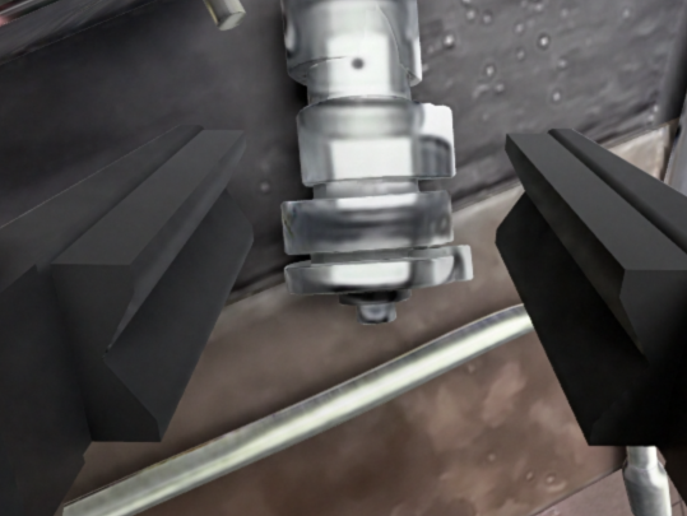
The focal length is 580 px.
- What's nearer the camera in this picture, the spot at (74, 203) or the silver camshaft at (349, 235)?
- the spot at (74, 203)
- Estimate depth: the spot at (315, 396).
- 5.7 inches
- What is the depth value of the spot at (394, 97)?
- 4.4 inches
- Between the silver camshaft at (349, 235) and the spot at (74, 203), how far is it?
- 2.1 inches
